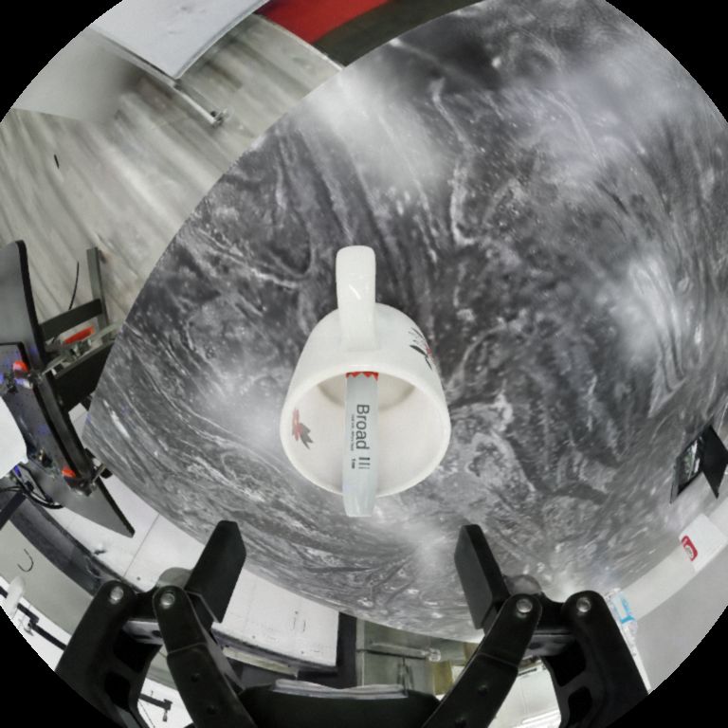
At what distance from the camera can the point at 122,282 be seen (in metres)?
1.144

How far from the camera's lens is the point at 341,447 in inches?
8.00

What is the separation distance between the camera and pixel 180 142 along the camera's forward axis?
89.1 centimetres

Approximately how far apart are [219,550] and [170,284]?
225 millimetres

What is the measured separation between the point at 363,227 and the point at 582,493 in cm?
43.8

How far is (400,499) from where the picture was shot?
0.312 m

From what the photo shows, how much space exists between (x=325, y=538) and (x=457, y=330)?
0.309m

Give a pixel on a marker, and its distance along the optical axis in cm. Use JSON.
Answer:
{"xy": [359, 398], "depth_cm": 18.0}

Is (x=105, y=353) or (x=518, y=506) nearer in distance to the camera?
(x=518, y=506)

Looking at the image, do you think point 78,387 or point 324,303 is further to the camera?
point 78,387

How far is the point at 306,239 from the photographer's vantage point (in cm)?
20.6

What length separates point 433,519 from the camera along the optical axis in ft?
1.080

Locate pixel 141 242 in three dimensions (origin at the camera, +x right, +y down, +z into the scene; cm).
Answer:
(-105.1, -57.6, 107.0)

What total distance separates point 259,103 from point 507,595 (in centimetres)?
144.7

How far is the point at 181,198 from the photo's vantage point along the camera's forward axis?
1.002 metres

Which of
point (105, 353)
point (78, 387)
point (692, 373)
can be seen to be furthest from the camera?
point (105, 353)

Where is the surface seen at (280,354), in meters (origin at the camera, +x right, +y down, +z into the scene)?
(-0.070, -0.007, 0.243)

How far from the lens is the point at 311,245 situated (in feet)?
0.681
